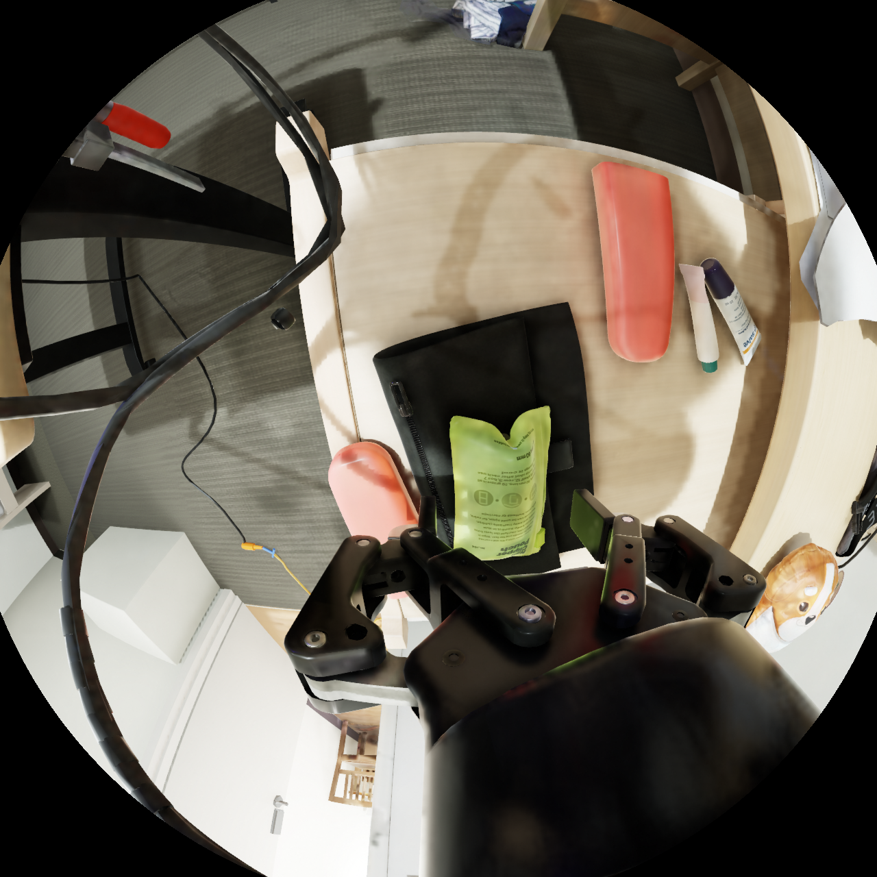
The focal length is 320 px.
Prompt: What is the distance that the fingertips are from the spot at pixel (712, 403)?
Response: 6.7in

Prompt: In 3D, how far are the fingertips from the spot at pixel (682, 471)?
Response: 5.9in

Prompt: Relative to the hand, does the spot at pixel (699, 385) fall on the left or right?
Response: right

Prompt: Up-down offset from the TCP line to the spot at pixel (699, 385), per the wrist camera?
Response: 2.8in up

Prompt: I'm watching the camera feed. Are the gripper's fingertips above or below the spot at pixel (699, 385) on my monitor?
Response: below

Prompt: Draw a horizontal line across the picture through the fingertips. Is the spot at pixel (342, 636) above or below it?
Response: below

